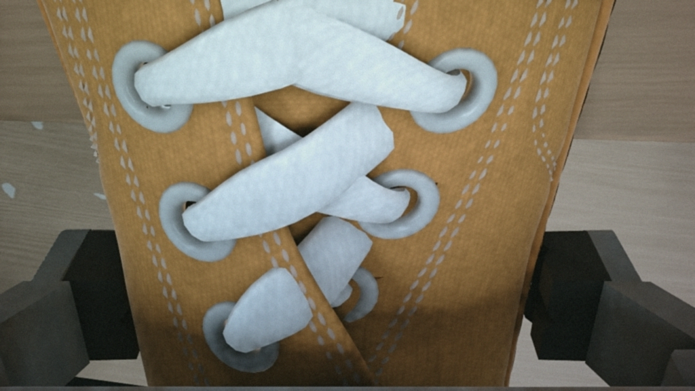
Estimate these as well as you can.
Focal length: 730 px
A string stretched from the spot at (55, 267) to the spot at (252, 40) would measure 64 millimeters.
From the lens, the spot at (55, 267) is about 120 millimeters away.
The vector from the spot at (438, 258) to the spot at (676, 199) has a length of 358 millimeters.
